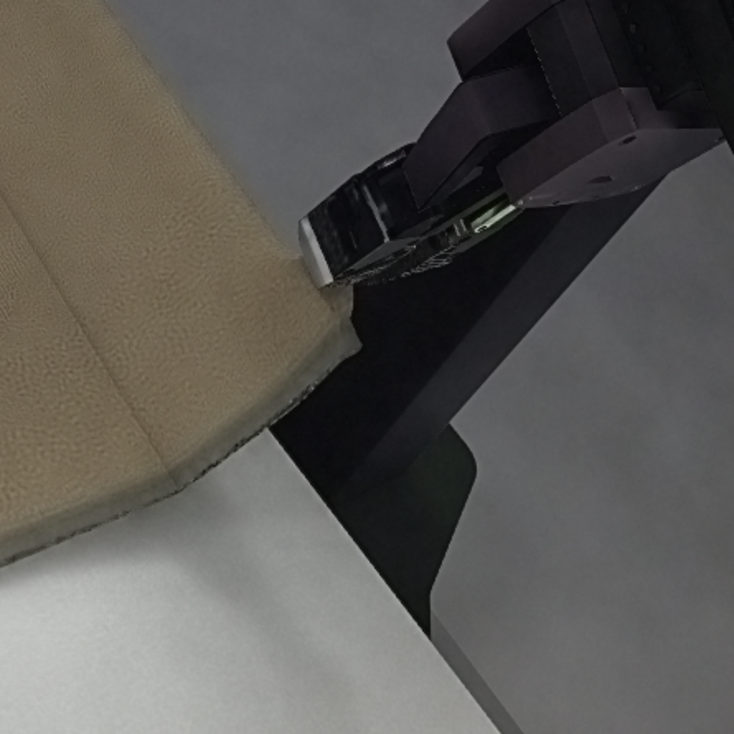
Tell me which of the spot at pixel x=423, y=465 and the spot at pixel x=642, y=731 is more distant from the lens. The spot at pixel x=642, y=731.
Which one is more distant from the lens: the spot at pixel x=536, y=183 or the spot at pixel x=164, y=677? The spot at pixel x=164, y=677.
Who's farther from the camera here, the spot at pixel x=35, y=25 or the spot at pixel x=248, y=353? The spot at pixel x=35, y=25.
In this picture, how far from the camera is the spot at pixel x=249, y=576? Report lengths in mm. 426mm.
